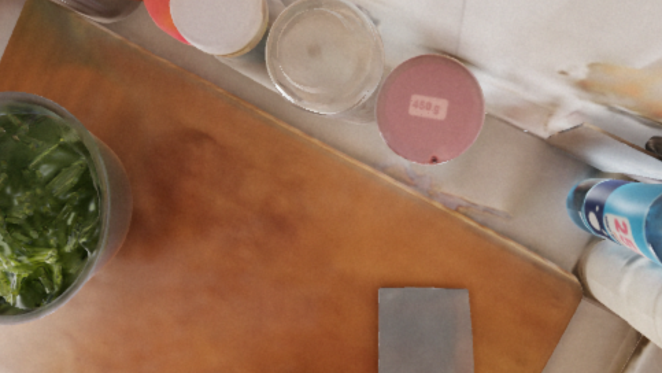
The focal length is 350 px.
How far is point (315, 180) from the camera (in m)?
0.399
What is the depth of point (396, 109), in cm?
27.1
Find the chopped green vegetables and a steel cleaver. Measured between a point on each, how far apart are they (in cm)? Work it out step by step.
Chopped green vegetables: pixel (56, 211), depth ≈ 35.4 cm
Steel cleaver: pixel (425, 370), depth ≈ 37.0 cm
Difference in the image plane ≈ 41.4 cm
Depth difference = 37.0 − 35.4 = 1.6 cm
Straight-line distance = √(difference in the image plane² + depth difference²) = √(41.4² + 1.6²) = 41.4 cm
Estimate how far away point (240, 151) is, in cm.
41.3
